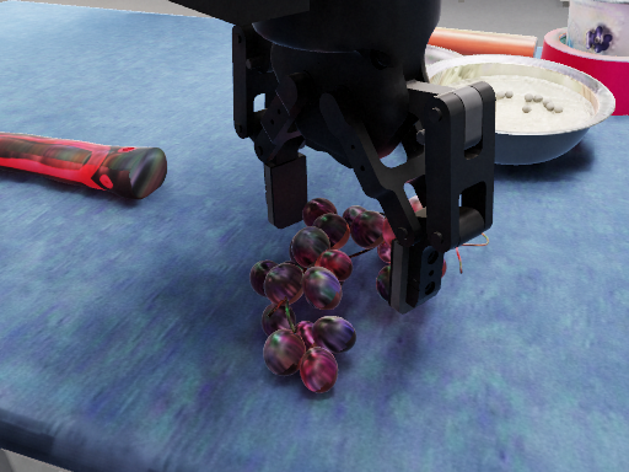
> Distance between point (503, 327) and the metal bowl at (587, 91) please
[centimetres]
It's about 24.0 cm.
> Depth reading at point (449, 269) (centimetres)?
Looks like 34.2 cm.
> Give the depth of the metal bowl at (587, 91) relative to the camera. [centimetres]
Its depth is about 46.1 cm.
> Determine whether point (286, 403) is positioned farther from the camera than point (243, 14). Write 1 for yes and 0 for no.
1
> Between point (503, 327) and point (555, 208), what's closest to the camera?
That would be point (503, 327).
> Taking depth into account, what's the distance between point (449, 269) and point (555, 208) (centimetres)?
Somewhere around 9.9 cm.
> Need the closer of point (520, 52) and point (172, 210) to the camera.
Point (172, 210), it seems.
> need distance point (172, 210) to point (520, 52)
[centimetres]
About 39.2 cm, straight-line.
